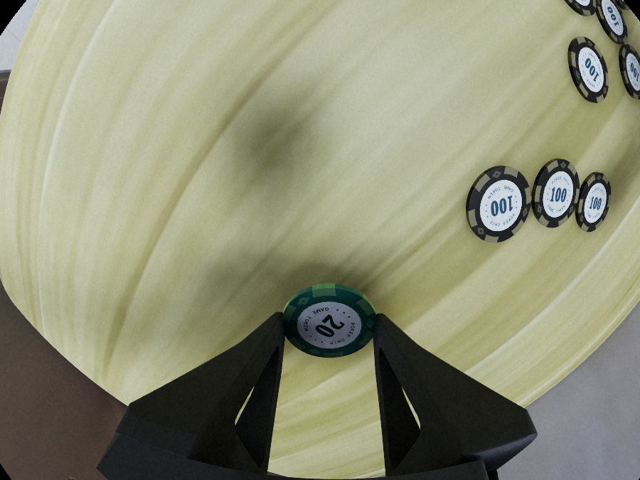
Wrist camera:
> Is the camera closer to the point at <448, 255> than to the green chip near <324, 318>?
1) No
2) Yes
1)
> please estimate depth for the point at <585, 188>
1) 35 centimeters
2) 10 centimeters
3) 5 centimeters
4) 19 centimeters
2)
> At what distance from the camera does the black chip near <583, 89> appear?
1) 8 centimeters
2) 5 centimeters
1)
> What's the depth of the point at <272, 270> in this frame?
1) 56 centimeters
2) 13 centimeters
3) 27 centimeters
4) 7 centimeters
2)
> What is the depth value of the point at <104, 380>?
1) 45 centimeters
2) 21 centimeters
2)
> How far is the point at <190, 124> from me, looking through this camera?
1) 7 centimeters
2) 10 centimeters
2)
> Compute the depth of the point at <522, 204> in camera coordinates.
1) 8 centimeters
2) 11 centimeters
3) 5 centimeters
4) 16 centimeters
2)
